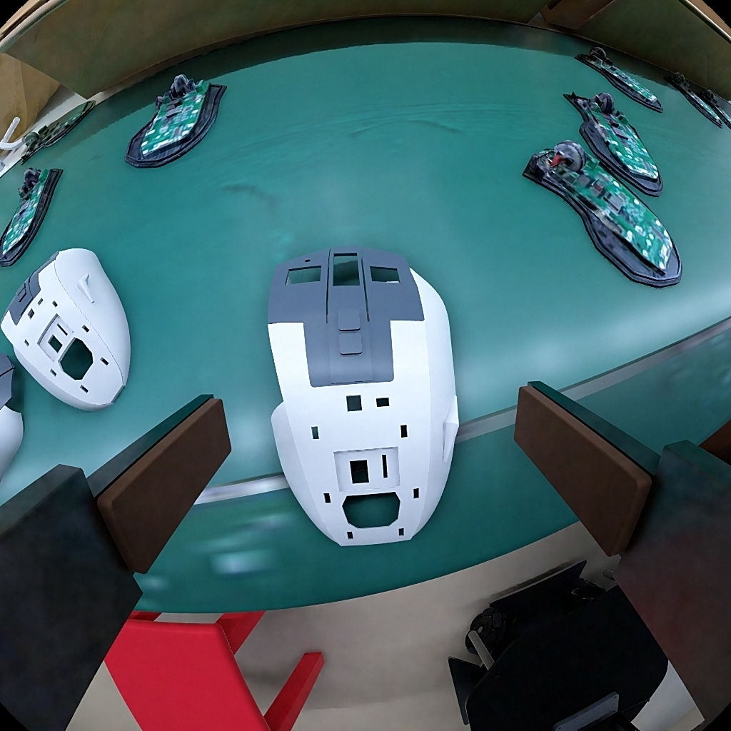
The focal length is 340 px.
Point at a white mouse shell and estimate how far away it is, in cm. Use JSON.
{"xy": [402, 368], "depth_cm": 9.5}
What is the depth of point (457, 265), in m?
0.141
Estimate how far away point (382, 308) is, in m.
0.103
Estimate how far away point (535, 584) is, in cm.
62.6
